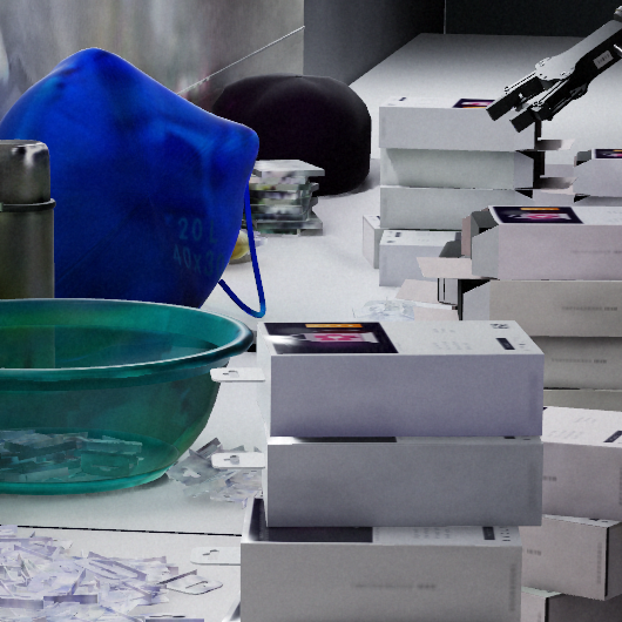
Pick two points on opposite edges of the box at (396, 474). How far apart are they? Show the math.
Physical size ≈ 16.4 cm
Edge pixels: (261, 471), (542, 478)
Size in pixels = √((542 − 261)² + (478 − 471)²) = 281 px
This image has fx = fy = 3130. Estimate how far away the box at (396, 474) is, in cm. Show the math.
Distance from the camera = focal length × physical size / size in pixels = 3130 × 16.4 / 281 = 182.7 cm
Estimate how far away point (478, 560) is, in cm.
179.6
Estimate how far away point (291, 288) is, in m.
3.612
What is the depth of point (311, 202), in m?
4.081
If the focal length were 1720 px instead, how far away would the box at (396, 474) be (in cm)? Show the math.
Distance from the camera = focal length × physical size / size in pixels = 1720 × 16.4 / 281 = 100.4 cm
